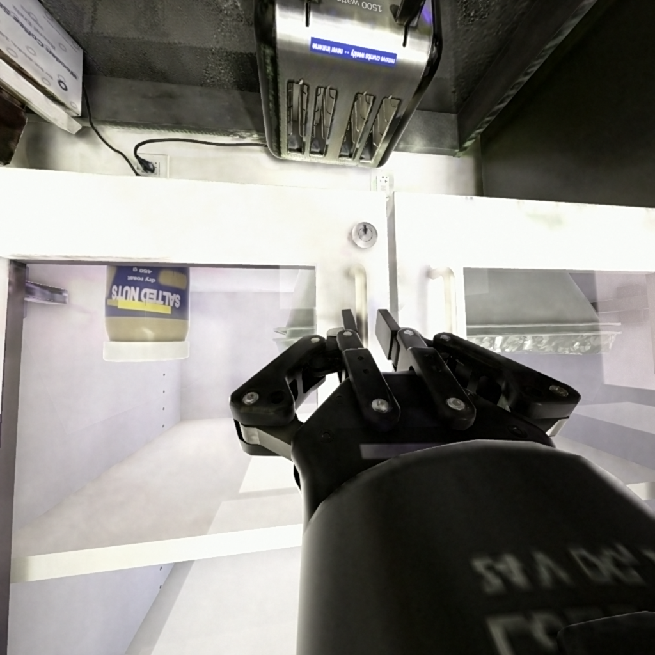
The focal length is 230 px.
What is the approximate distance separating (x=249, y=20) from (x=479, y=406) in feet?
2.34

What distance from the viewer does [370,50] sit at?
1.068 feet

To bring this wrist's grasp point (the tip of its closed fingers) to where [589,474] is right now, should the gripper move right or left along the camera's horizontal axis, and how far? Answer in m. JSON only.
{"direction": "right", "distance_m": 0.016}

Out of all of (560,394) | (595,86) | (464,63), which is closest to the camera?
(560,394)

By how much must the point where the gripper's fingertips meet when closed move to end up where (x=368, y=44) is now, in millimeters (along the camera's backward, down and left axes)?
(-149, -396, -31)

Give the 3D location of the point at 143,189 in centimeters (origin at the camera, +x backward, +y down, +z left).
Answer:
(-17.8, -10.8, 14.4)

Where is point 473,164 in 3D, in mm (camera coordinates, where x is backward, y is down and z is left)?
(-631, -453, -405)

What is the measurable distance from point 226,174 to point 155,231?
0.49m

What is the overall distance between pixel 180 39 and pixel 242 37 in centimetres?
12.4

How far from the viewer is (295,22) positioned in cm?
30.1

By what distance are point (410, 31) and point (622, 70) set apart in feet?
1.03

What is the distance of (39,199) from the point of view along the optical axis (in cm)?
16.8

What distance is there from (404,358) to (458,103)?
0.80 m

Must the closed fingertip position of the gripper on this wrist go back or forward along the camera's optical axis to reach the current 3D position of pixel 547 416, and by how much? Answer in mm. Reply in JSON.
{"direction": "back", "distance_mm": 89}

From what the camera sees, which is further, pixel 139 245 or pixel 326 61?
pixel 326 61

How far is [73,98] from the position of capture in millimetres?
439

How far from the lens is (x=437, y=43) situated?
1.090ft

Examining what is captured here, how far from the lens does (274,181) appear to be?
56.3cm

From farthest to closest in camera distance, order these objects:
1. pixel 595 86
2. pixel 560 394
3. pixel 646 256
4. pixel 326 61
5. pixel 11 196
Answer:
pixel 595 86 > pixel 326 61 > pixel 646 256 > pixel 11 196 > pixel 560 394

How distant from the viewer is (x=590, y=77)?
365mm

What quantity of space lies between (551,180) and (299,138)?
50.7 centimetres

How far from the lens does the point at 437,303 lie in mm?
202

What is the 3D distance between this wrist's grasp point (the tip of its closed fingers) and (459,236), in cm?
12.8

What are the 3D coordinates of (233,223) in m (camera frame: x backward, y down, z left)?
(-0.185, -0.085, 0.076)

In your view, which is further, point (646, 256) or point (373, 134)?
point (373, 134)

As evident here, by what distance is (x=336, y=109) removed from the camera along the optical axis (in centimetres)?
39.9

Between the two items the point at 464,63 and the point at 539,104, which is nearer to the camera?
the point at 539,104
